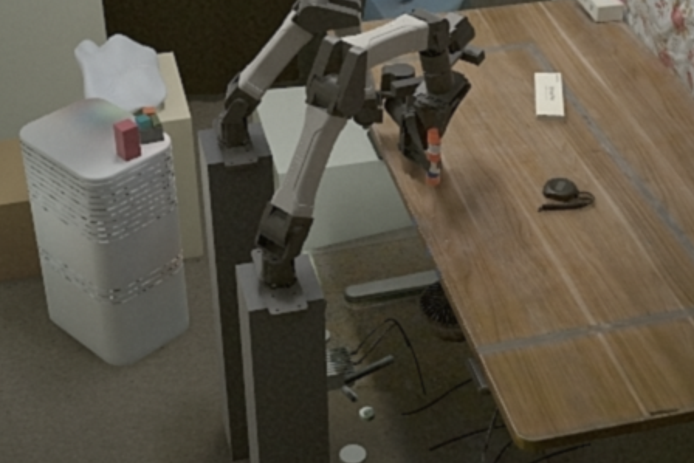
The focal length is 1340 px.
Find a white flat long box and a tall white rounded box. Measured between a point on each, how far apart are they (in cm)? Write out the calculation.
White flat long box: at (550, 85), depth ≈ 306.1 cm
Tall white rounded box: at (68, 166), depth ≈ 331.1 cm
Difference in the image plane ≈ 117.3 cm
Depth difference = 331.1 - 306.1 = 25.0 cm
Total distance = √(difference in the image plane² + depth difference²) = √(117.3² + 25.0²) = 119.9 cm
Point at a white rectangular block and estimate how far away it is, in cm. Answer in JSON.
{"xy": [601, 2], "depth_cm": 335.8}
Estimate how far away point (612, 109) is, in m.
3.00
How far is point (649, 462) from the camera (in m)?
3.26
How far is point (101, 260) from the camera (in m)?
3.39
